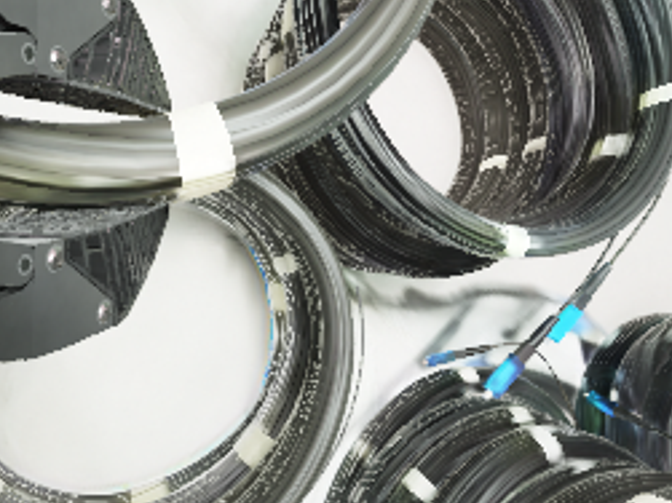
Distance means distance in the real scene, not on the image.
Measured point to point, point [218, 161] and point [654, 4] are 36 centimetres apart.
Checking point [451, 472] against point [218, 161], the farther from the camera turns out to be point [451, 472].
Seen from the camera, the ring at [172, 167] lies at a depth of 16 centimetres.
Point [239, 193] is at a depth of 37 centimetres.
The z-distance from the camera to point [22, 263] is 12 centimetres.
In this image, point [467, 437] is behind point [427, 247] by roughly 8 centimetres.
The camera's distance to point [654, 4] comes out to 38 centimetres.
